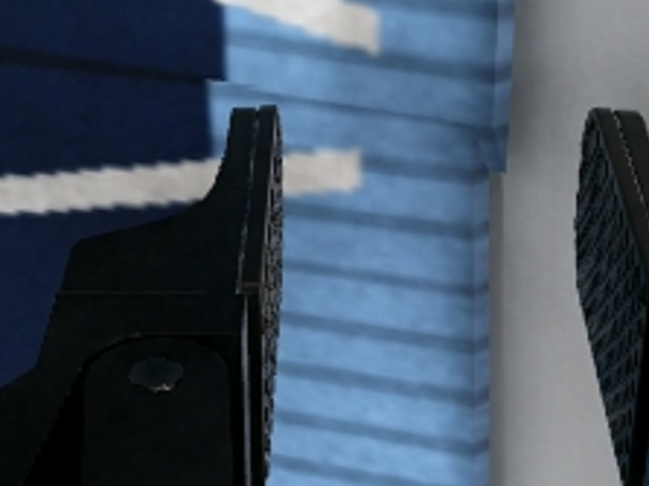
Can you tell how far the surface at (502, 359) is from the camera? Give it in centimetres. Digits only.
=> 19.5
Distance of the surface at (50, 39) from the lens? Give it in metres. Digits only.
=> 0.193
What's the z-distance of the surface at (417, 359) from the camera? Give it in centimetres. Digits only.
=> 19.3
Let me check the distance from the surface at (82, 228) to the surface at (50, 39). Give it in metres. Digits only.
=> 0.024
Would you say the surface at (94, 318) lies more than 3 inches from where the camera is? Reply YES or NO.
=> YES.
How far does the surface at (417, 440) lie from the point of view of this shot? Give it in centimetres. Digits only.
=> 19.8
